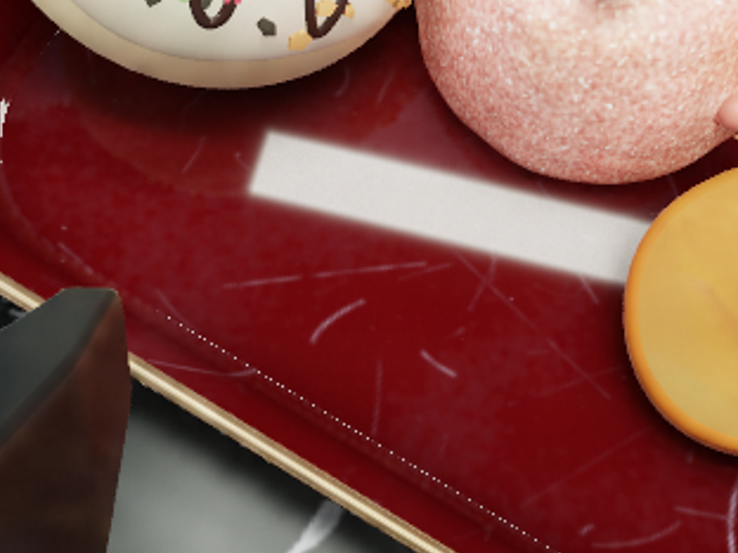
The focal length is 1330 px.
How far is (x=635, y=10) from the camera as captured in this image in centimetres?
16.9

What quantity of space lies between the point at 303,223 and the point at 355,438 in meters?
0.032

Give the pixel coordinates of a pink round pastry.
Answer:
[609,20]

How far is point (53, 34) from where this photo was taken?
0.203 meters

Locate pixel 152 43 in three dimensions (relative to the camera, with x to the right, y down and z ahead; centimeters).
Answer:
(-2.8, -3.0, 17.3)

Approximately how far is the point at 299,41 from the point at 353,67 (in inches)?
1.03

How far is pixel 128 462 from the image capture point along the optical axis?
188mm

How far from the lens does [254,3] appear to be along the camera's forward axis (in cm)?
17.0

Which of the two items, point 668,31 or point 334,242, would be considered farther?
point 334,242

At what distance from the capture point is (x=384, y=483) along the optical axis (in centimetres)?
17.4

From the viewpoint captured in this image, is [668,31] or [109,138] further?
[109,138]

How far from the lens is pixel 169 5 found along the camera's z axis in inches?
6.61

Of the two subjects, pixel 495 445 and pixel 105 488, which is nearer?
pixel 105 488

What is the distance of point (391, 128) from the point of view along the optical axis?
0.649 feet

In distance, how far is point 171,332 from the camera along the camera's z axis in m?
0.188

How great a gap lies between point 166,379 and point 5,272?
0.026 metres

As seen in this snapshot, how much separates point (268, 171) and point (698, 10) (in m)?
0.066

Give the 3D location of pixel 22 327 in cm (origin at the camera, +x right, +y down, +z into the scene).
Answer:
(-2.4, 0.4, 9.3)
